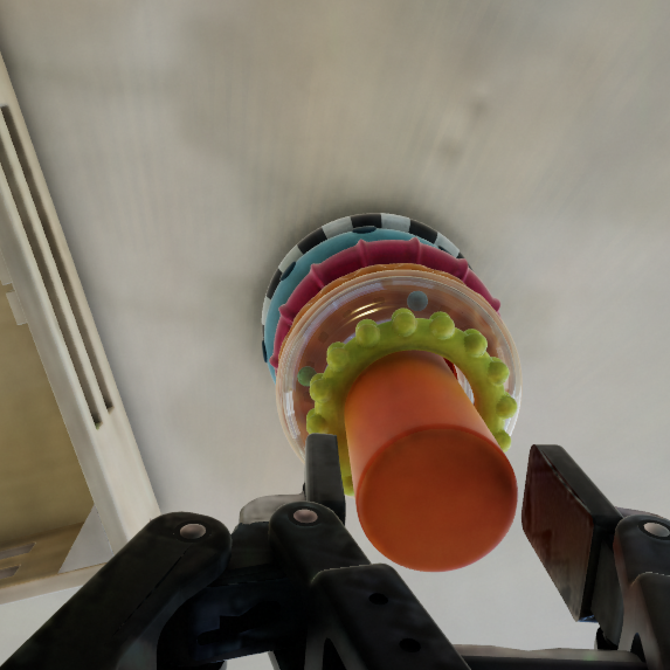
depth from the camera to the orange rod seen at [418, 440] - 6.8 in
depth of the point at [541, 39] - 13.1 in
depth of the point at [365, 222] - 12.9 in
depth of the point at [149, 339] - 14.2 in
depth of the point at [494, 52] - 13.1 in
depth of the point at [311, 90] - 13.2 in
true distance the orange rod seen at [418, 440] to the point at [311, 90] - 8.5 in
